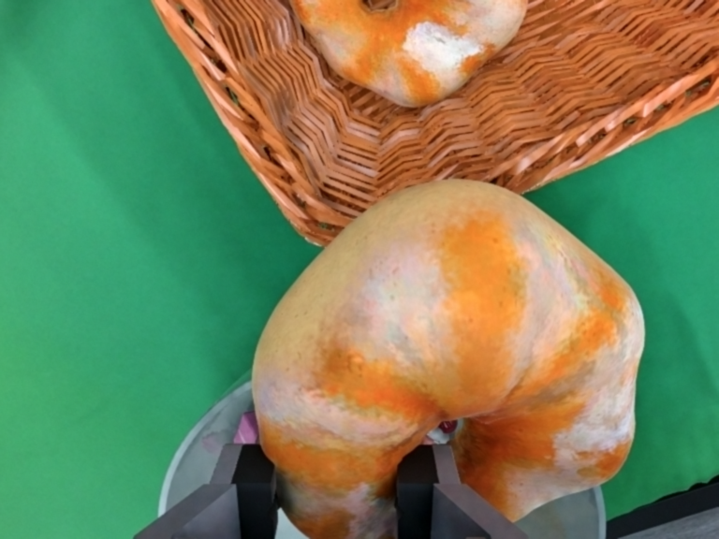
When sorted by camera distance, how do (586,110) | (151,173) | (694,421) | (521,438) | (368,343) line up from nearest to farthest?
(368,343) → (521,438) → (586,110) → (151,173) → (694,421)

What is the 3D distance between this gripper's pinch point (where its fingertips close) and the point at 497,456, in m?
0.04

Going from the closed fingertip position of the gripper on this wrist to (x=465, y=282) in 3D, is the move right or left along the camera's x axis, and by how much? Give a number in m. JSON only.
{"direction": "right", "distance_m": 0.028}

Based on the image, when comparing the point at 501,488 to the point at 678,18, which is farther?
the point at 678,18

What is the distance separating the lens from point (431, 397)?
12.5cm

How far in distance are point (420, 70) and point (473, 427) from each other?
6.08 inches

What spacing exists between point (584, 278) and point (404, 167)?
0.12 m

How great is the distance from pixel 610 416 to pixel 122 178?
26.1 cm

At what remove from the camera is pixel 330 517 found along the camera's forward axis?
137mm

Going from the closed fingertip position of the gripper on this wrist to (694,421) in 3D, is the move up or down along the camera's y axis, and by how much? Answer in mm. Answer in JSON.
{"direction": "down", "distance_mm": 41}

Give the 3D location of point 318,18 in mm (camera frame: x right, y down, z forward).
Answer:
(-18, -109, 239)

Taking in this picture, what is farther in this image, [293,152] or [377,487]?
[293,152]

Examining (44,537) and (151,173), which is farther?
(44,537)

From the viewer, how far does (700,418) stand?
338 mm

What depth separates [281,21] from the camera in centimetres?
24.2

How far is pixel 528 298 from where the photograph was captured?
0.382ft

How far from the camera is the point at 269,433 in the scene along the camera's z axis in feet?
0.44

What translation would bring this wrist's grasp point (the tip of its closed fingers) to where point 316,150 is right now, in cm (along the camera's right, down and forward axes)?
(-1.2, -10.2, 8.1)

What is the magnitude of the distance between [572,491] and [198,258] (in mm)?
227

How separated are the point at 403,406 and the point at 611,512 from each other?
1.024 ft

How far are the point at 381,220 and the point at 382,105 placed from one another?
16.1 centimetres

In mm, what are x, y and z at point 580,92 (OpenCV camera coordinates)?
(87, -70, 218)

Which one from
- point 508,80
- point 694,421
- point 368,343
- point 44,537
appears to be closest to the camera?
point 368,343

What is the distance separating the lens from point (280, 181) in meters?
0.20

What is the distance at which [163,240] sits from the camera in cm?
30.8

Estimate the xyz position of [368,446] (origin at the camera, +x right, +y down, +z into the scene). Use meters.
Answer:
(0.002, 0.042, 0.130)

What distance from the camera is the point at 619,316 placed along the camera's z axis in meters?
0.13
